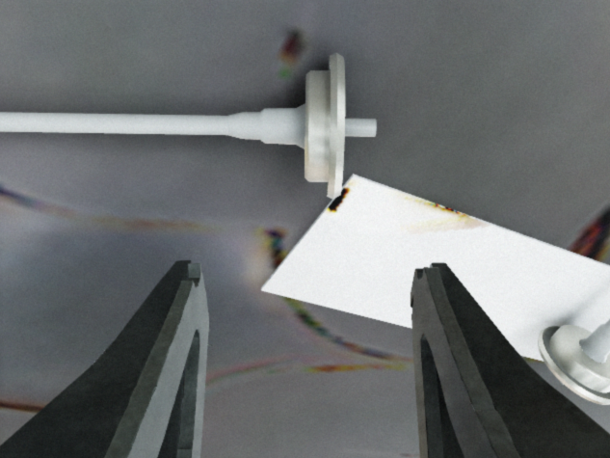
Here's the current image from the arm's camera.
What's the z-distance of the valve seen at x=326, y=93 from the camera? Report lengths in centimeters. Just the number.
14.6

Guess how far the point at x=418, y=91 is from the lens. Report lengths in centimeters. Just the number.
17.2

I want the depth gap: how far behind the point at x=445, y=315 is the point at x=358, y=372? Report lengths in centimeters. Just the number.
15.0

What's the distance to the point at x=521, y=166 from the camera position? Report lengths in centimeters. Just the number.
19.2

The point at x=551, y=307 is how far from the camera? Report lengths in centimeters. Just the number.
23.6

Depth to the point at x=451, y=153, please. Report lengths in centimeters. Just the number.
18.7

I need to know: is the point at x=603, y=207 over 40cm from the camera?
No

